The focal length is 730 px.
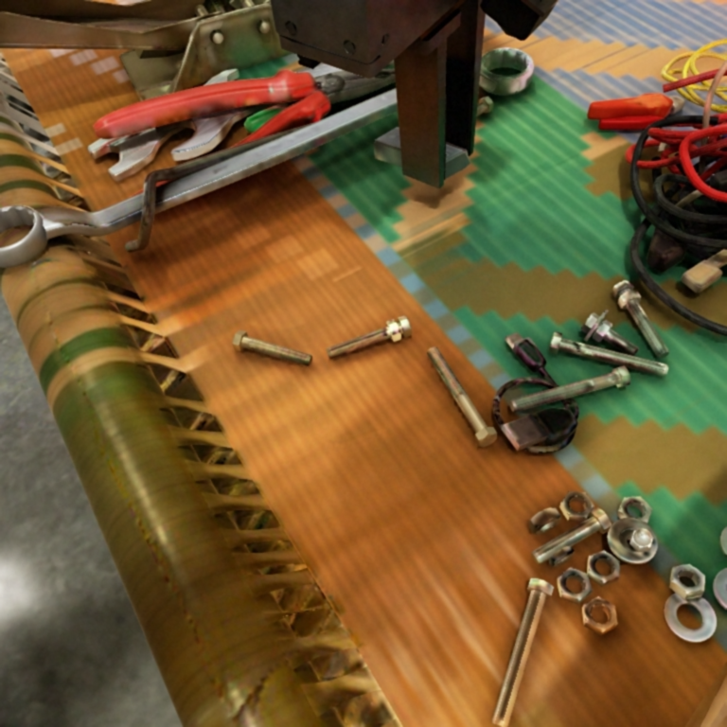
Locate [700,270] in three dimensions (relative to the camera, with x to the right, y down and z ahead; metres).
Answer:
(0.158, -0.044, 0.341)

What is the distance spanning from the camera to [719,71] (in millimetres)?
339

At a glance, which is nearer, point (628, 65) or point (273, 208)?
point (273, 208)

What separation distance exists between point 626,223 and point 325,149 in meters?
0.179

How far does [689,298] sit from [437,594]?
0.623 ft

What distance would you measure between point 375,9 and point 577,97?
24.3cm

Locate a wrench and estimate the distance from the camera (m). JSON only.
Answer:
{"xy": [130, 162], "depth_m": 0.434}

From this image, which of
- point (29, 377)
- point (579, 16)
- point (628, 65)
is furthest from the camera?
point (29, 377)

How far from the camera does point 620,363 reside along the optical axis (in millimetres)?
325

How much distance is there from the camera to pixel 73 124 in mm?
473

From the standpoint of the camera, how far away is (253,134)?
16.64 inches

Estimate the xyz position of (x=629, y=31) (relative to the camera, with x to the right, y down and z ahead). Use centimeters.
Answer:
(17.7, -22.1, 48.5)

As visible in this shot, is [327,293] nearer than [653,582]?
No

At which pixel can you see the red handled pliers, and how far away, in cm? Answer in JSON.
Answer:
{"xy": [260, 92], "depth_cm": 43.8}

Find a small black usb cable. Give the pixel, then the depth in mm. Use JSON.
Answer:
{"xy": [544, 420], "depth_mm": 305}

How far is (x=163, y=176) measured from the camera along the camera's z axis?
0.385 m

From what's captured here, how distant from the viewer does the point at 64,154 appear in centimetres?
45.5

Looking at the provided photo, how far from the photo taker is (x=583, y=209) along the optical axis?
15.37 inches

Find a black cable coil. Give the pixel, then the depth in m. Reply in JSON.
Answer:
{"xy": [679, 243], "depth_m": 0.351}

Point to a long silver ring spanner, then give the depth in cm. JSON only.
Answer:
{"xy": [289, 149], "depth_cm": 40.1}

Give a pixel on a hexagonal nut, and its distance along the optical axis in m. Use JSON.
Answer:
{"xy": [587, 608], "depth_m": 0.263}

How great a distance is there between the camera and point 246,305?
14.55 inches

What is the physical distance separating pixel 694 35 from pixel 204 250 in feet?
1.145
